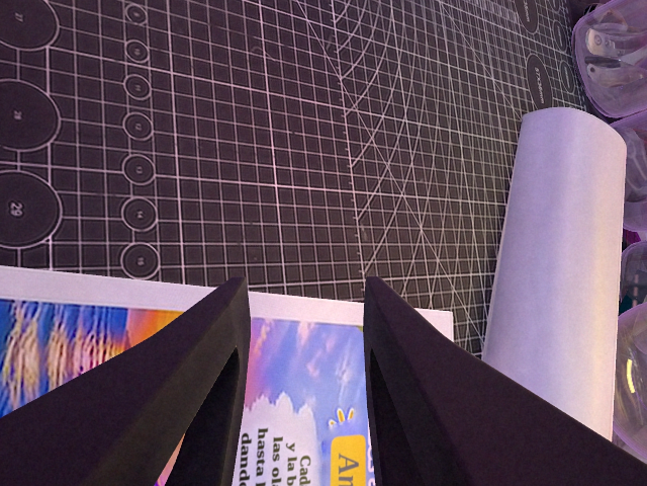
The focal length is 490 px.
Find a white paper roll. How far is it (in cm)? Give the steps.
Location: (578, 236)
Edges: (499, 269), (619, 275)
Size in pixels = √((619 - 499)² + (275 - 269)²) = 120 px
Physical size ≈ 7.5 cm
Depth = focal length × physical size / size in pixels = 490 × 7.5 / 120 = 30.6 cm
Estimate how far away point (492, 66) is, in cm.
37.7
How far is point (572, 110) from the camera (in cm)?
36.1
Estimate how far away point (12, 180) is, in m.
0.18
